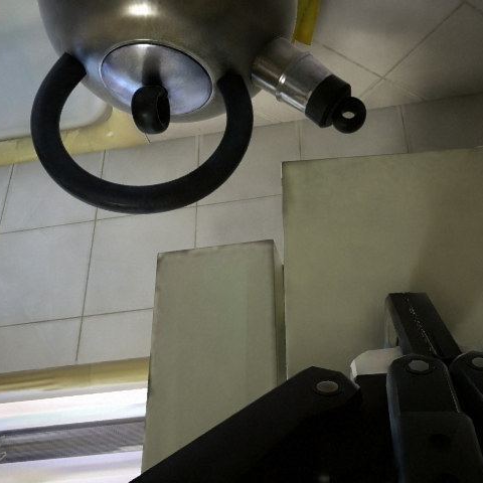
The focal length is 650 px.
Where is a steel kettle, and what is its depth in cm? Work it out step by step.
Location: (258, 29)
Edges: (32, 107), (252, 107)
Span in the image = 252 - 32 = 220 px
Actual span ≈ 14.3 cm
Depth = focal length × actual span / span in the image = 650 × 14.3 / 220 = 42.2 cm
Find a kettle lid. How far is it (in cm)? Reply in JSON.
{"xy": [142, 76], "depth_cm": 43.1}
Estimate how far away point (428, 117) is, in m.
0.665
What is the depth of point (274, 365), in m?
0.217
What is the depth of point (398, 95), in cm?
66.8
